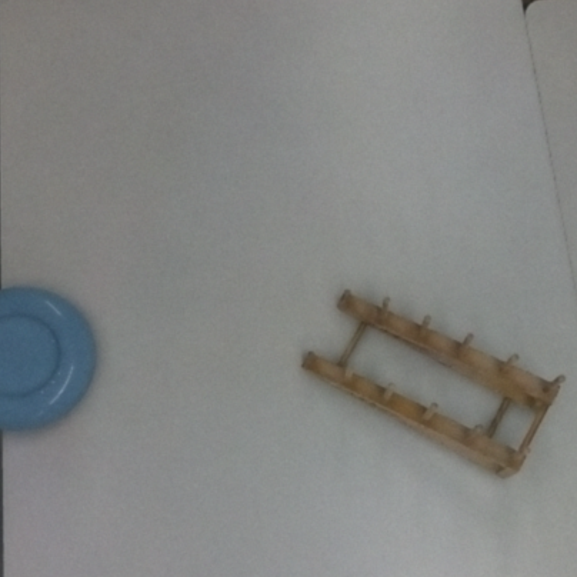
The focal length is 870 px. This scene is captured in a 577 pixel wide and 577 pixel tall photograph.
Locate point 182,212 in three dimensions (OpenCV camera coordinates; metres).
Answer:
(-0.152, -0.109, 1.262)

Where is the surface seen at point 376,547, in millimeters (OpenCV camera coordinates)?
(114, 336, 1116)

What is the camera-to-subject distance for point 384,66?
4.301 ft

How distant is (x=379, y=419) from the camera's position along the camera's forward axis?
1162mm

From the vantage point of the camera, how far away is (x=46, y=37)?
1355 mm

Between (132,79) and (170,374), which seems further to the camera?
(132,79)

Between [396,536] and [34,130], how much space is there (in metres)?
0.781

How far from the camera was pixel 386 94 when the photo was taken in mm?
1298

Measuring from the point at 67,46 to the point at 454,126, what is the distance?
598 millimetres

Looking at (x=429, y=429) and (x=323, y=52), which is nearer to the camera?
(x=429, y=429)

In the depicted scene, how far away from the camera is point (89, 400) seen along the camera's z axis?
3.909 ft

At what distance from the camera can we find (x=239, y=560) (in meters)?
1.121

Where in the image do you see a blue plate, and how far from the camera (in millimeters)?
[43, 369], 1168 millimeters

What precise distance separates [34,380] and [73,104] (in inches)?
16.73

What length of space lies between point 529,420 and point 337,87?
0.558 m

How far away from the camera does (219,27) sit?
1.344 metres

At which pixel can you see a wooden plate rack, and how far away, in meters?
(502, 456), 1.049 meters

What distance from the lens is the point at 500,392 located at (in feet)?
3.772

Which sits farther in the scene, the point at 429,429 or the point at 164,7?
the point at 164,7
